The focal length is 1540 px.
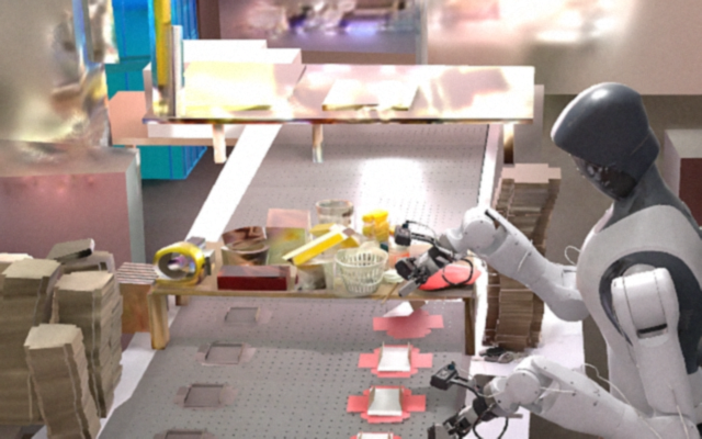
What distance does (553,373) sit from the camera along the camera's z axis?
3.093 meters

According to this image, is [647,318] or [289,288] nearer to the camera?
[647,318]

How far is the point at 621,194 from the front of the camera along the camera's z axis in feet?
10.725

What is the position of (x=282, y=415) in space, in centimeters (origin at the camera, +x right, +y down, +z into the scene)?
(-16.9, 48.1, 378.4)

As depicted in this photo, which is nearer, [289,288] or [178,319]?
[289,288]

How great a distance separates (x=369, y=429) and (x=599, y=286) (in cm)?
75.0

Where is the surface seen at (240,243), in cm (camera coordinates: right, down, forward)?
(-30.1, 6.4, 419.9)

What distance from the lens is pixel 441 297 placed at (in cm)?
399.1

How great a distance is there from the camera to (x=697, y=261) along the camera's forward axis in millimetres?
3227

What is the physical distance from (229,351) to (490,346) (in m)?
0.699

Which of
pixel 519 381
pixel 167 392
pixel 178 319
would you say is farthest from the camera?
pixel 178 319

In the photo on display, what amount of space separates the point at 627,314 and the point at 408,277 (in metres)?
0.715

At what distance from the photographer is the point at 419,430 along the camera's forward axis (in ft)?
12.091

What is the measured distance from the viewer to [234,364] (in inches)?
159.55

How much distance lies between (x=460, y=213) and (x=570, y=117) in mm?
1842

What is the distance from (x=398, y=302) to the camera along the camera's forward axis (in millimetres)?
4361

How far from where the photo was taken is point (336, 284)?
13.399 feet
